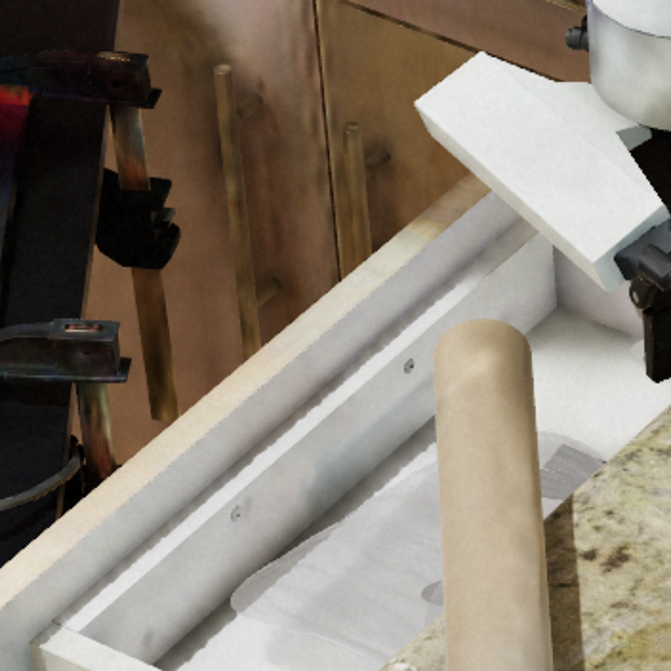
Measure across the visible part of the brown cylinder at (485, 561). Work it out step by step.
Real size ≈ 4.5 cm
Edge pixels: (442, 565), (544, 558)
Apparent size = √((544 - 442)² + (565 - 558)²) = 102 px
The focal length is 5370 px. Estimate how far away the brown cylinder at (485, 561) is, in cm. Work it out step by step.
Distance from the camera = focal length · real size / apparent size = 5370 · 4.5 / 102 = 236.9 cm
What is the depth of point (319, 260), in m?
3.076
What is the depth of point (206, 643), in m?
2.556
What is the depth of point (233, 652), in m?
2.549
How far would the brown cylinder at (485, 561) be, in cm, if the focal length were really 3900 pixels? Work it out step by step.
Distance from the camera = focal length · real size / apparent size = 3900 · 4.5 / 102 = 172.1 cm
